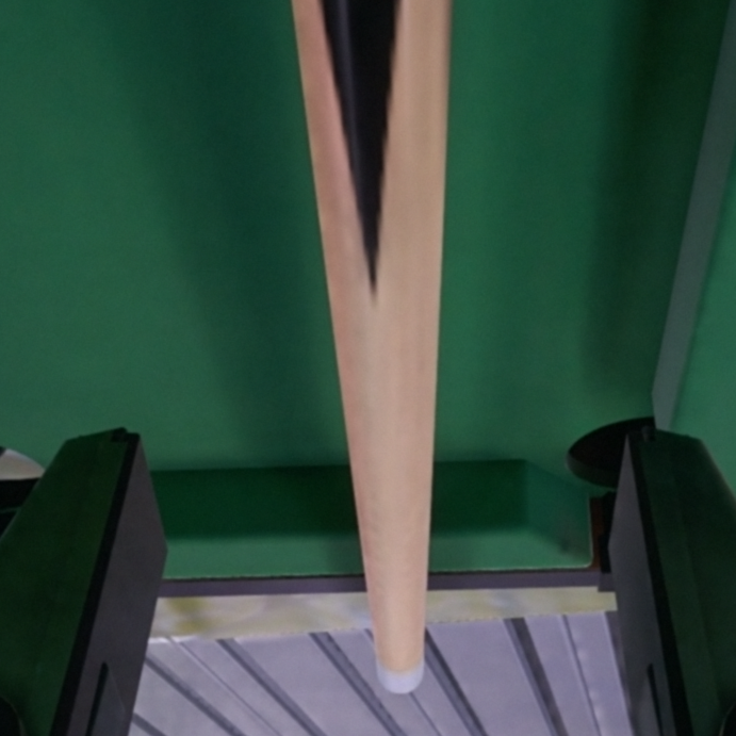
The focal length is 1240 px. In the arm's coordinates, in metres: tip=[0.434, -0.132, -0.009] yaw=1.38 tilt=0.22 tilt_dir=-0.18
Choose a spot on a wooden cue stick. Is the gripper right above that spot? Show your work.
Wooden cue stick: pixel (376, 261)
Going straight down, the gripper lands at: (390, 250)
Error right in the image: about -0.002 m
Error up in the image: about -0.002 m
Image right, in the arm's axes = (cos(yaw), sin(yaw)) = (cos(1.38), sin(1.38)) = (0.190, 0.982)
Image up, in the arm's axes = (-sin(yaw), cos(yaw)) = (-0.982, 0.190)
Move = error right * image right + error up * image up = -0.002 * (0.190, 0.982) + (-0.002) * (-0.982, 0.190) = (0.002, -0.002) m
Target = tip + move = (0.434, -0.132) + (0.002, -0.002) = (0.436, -0.134) m
Distance to move = sqrt(0.002^2 + (-0.002)^2) = 0.003 m
Lined up (within 0.02 m)? 0.003 < 0.02, so yes
